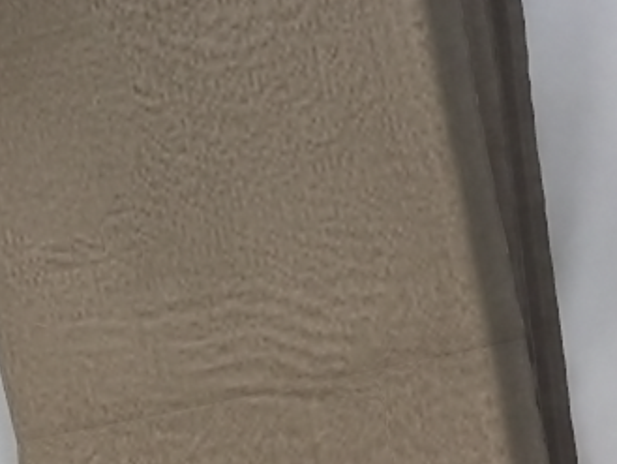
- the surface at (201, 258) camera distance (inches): 19.7
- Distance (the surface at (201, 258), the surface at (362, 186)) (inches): 2.2
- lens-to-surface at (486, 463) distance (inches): 18.4
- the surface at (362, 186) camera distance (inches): 19.3
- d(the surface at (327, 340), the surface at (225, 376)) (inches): 1.4
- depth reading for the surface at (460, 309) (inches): 19.2
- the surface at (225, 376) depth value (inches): 19.7
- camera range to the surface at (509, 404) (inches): 18.7
